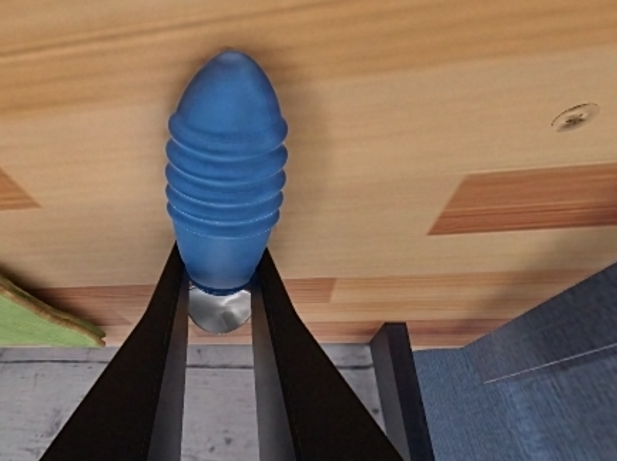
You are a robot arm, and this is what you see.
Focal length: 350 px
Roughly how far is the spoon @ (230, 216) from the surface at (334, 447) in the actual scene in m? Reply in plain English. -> About 0.041 metres, straight-line.
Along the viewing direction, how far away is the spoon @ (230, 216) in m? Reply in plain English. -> Looks like 0.066 metres.
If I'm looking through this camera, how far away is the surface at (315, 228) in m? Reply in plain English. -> 0.109 metres, roughly.
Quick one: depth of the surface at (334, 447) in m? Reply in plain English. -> 0.061 metres from the camera.
